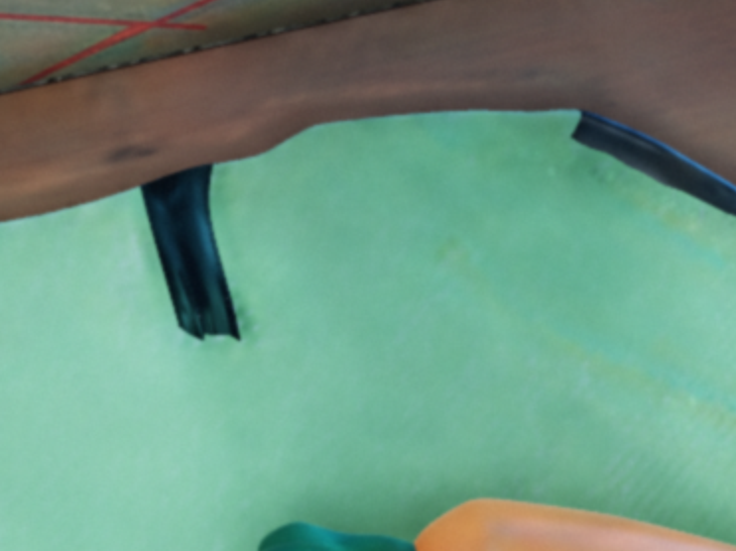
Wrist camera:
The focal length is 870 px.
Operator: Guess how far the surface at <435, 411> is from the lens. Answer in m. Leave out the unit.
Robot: 0.192
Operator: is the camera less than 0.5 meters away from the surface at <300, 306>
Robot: Yes.
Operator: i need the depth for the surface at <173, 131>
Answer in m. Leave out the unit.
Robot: 0.205
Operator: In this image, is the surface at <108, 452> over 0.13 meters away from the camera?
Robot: Yes.
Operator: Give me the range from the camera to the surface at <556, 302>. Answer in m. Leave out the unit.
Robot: 0.197
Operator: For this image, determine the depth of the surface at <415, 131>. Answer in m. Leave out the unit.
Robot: 0.202
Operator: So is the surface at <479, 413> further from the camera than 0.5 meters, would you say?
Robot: No.
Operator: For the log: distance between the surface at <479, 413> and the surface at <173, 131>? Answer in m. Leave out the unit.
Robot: 0.096
